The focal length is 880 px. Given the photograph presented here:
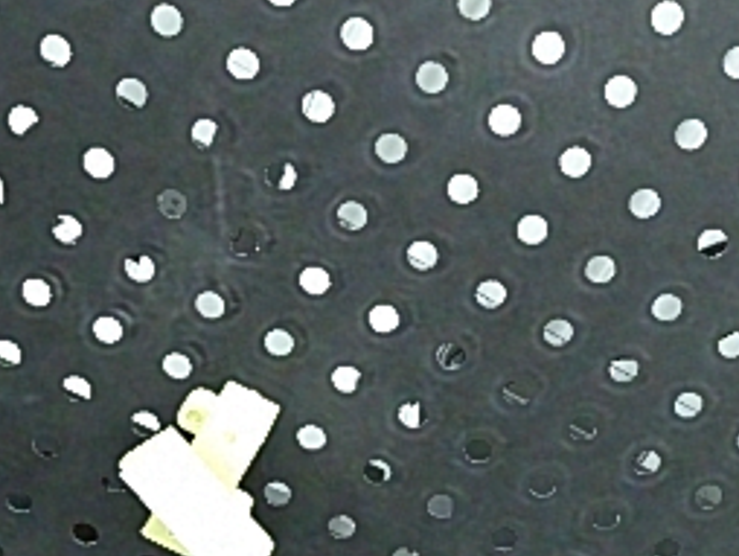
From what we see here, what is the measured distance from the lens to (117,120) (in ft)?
0.580

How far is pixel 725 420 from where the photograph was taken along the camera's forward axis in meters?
0.181

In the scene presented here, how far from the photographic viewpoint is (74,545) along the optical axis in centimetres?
21.6

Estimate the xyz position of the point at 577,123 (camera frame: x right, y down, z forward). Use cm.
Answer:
(3.9, -2.9, 16.2)

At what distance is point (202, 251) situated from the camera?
184 millimetres

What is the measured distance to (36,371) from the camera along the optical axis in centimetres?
20.0

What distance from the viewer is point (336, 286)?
0.598ft

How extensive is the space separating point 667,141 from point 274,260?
8.1 centimetres

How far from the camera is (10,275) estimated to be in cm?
19.3

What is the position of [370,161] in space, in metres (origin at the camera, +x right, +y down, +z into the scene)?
(0.000, -0.023, 0.171)

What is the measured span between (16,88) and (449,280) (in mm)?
91

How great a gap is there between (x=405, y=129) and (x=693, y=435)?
0.088 metres

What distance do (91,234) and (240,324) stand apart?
3.4 centimetres

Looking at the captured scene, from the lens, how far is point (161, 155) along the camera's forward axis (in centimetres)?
17.8

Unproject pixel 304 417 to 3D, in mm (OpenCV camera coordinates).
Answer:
(-13, 29, 195)

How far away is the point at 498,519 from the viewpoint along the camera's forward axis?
0.647 ft
